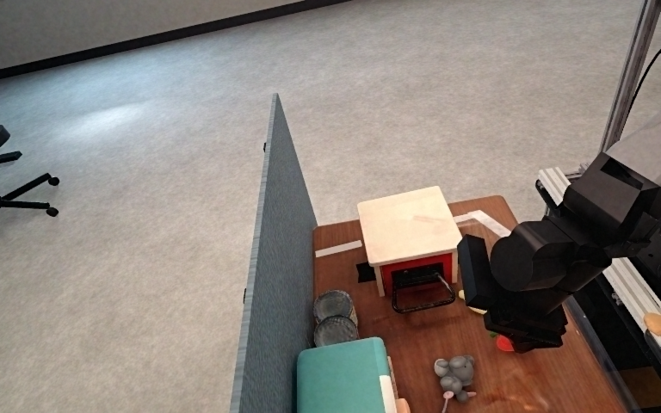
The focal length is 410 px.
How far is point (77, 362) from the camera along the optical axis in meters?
1.56

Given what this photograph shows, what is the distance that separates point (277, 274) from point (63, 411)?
139.0cm

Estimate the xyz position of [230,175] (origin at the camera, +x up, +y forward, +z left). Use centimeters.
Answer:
(17.1, 229.2, 56.1)

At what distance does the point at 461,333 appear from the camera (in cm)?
63.6

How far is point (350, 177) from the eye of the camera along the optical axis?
6.795ft

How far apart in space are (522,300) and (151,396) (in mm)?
1343

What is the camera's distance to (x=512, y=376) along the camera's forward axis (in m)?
0.57

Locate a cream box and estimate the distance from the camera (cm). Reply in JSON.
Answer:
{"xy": [436, 232], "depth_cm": 66.1}

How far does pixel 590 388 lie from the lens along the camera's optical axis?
1.786 ft

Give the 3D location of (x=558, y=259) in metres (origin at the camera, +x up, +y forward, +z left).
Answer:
(-0.053, 0.412, -0.229)

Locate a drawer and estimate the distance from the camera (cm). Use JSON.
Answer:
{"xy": [423, 275], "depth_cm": 67.1}

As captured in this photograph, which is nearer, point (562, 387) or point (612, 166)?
point (612, 166)

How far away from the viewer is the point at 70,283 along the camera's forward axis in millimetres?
1891

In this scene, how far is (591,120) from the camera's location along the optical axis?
203.5cm

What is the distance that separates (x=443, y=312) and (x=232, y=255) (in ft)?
4.29

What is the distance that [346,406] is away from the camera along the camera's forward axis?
0.44 metres

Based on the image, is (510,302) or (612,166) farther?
(510,302)

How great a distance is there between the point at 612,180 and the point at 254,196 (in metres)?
1.83

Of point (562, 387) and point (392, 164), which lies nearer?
point (562, 387)

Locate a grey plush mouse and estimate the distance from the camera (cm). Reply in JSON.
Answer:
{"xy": [462, 369], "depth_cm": 56.0}
